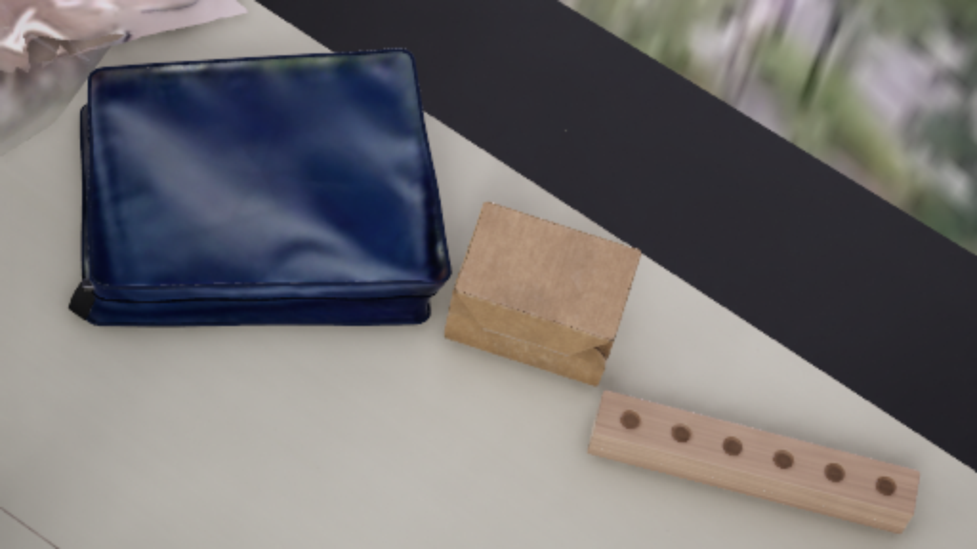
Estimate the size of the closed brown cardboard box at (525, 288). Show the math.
Real size ≈ 10.2 cm
Endpoints: (461, 268), (621, 319)
Size in pixels = sqrt((621 - 461)^2 + (319 - 268)^2) = 168 px
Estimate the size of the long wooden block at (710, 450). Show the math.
Real size ≈ 20.3 cm
Endpoints: (593, 420), (915, 504)
Size in pixels = sqrt((915 - 593)^2 + (504 - 420)^2) = 333 px
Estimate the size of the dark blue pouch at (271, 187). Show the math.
Real size ≈ 22.0 cm
Endpoints: (82, 189), (438, 186)
Size in pixels = sqrt((438 - 82)^2 + (189 - 186)^2) = 356 px
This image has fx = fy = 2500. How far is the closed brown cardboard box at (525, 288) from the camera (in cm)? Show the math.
Depth = focal length * real size / size in pixels = 2500 * 10.2 / 168 = 151.8 cm
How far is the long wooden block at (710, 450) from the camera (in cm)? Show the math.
Depth = focal length * real size / size in pixels = 2500 * 20.3 / 333 = 152.4 cm
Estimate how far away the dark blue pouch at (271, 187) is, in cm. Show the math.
Depth = focal length * real size / size in pixels = 2500 * 22.0 / 356 = 154.5 cm
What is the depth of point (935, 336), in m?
2.03
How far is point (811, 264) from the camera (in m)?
2.05
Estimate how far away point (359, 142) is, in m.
1.57
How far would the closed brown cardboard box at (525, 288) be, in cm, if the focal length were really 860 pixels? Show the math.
Depth = focal length * real size / size in pixels = 860 * 10.2 / 168 = 52.2 cm
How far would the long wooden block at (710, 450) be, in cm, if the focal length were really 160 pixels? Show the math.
Depth = focal length * real size / size in pixels = 160 * 20.3 / 333 = 9.8 cm
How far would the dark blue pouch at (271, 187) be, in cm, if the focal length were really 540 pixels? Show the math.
Depth = focal length * real size / size in pixels = 540 * 22.0 / 356 = 33.4 cm
